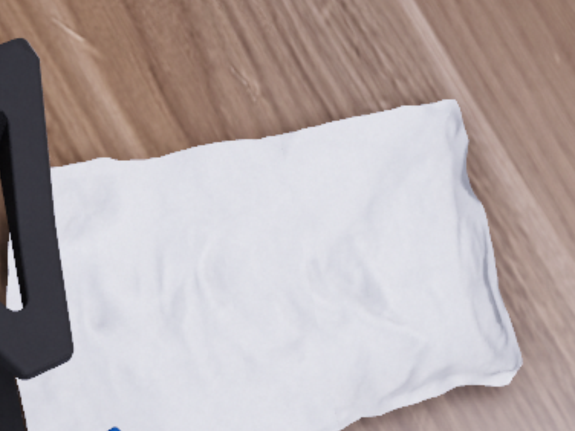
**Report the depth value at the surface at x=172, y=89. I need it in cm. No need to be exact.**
Estimated at 78cm.

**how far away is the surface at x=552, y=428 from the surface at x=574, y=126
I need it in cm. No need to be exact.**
That's roughly 10cm.

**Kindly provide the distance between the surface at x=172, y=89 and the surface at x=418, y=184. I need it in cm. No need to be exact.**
Roughly 9cm in a straight line.

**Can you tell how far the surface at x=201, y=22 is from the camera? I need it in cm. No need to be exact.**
Close to 79cm.

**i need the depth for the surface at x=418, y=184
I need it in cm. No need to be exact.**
Roughly 76cm.

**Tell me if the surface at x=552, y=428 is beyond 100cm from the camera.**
Nope

